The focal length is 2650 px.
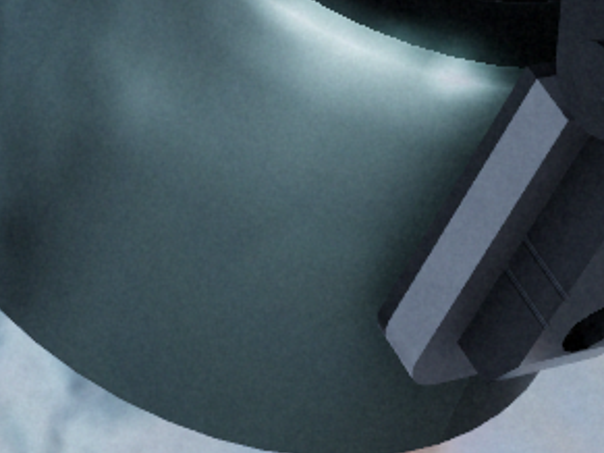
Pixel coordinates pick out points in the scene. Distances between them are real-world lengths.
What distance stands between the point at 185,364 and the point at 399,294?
0.077 feet

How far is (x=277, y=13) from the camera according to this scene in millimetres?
235

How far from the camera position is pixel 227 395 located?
25.9 centimetres

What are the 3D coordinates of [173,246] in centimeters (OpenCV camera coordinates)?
(-1.2, 0.2, 25.0)

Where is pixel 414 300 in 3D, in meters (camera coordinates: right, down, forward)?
(0.010, 0.007, 0.246)

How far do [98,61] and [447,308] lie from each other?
0.130 ft

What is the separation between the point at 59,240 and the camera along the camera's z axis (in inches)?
10.07

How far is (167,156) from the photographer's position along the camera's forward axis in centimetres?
24.6

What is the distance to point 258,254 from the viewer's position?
0.249 m

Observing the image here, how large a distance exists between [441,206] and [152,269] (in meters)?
0.028

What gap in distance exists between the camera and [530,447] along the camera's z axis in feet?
1.242

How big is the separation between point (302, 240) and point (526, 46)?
0.028m

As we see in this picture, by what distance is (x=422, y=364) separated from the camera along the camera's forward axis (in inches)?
9.77

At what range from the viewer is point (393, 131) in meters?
0.240

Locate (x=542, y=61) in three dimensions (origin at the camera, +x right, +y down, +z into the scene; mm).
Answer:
(22, -15, 240)

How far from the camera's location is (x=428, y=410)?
0.267 m
